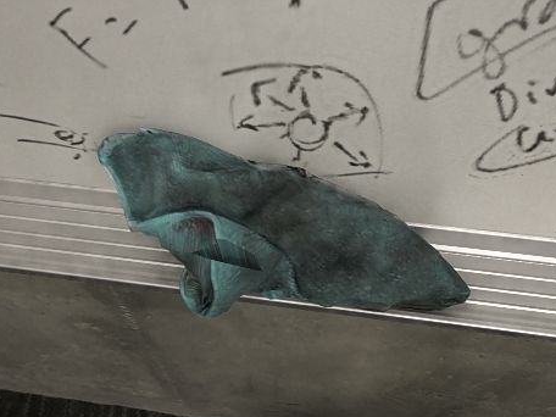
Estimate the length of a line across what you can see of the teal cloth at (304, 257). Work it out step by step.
Actual span ≈ 24.8 cm
Endpoints: (120, 205), (464, 303)
Span in pixels = √((464 - 120)² + (303 - 205)²) = 358 px
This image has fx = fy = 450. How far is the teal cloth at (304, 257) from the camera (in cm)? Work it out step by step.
Distance from the camera = focal length × actual span / span in pixels = 450 × 24.8 / 358 = 31.2 cm
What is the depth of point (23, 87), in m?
0.290
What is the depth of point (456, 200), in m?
0.318
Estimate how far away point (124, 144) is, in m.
0.299
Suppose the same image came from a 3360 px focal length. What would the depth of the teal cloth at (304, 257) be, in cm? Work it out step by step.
Distance from the camera = focal length × actual span / span in pixels = 3360 × 24.8 / 358 = 232.8 cm
